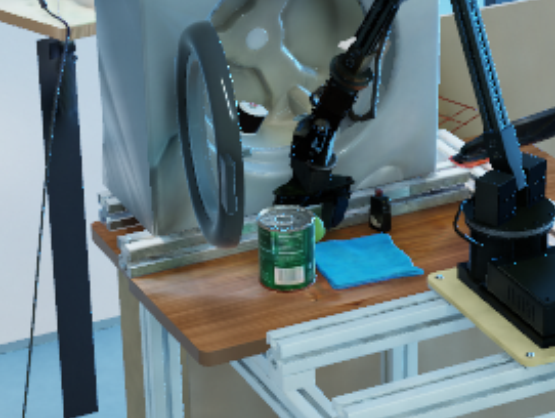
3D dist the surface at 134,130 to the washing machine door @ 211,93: 1.0 ft.
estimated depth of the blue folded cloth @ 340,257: 8.1 ft.
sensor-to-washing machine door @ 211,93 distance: 7.1 ft.
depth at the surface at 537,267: 7.3 ft.
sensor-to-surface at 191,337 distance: 7.6 ft.
